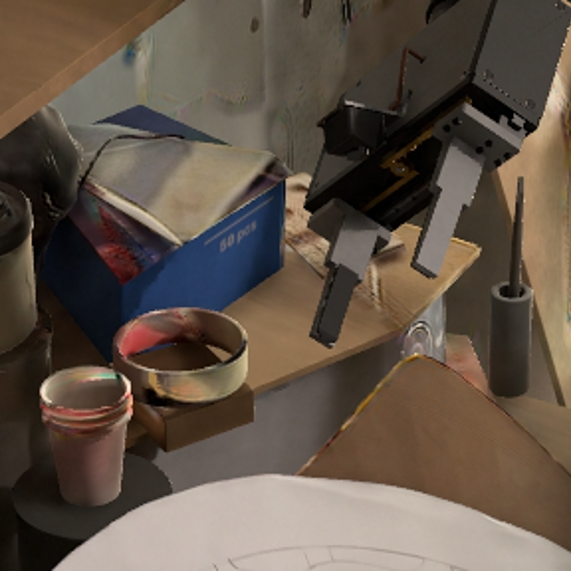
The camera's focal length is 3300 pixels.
The real width of the pinkish cup at [96, 393] is roughly 0.04 m.
The camera sees the cream tape roll at [159, 330] at a depth of 1.86 m.
The breadth of the cream tape roll at [159, 330] is about 0.07 m.
From one end to the other, the pinkish cup at [96, 393] is roughly 0.07 m.
